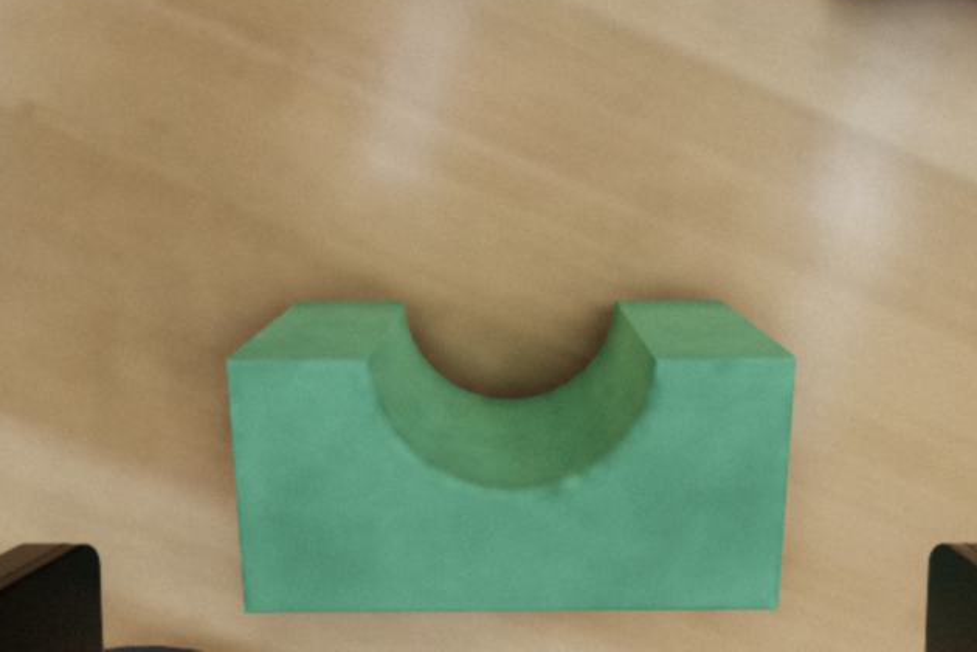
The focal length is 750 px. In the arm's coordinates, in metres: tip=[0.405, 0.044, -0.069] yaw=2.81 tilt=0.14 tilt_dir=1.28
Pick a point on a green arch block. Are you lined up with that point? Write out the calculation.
Green arch block: pixel (641, 466)
Spot straight below the gripper: (512, 536)
Offset right in the image: about 0.018 m
Offset up in the image: about 0.010 m
Image right, in the arm's axes = (cos(yaw), sin(yaw)) = (cos(2.81), sin(2.81)) = (-0.946, 0.326)
Image up, in the arm's axes = (-sin(yaw), cos(yaw)) = (-0.326, -0.946)
Move = offset right * image right + offset up * image up = 0.018 * (-0.946, 0.326) + 0.010 * (-0.326, -0.946) = (-0.020, -0.004) m
New position = tip + move = (0.405, 0.044) + (-0.020, -0.004) = (0.385, 0.040) m
Length of the move = sqrt((-0.020)^2 + (-0.004)^2) = 0.02040 m
Lined up (within 0.02 m)? 0.02040 >= 0.02, so no
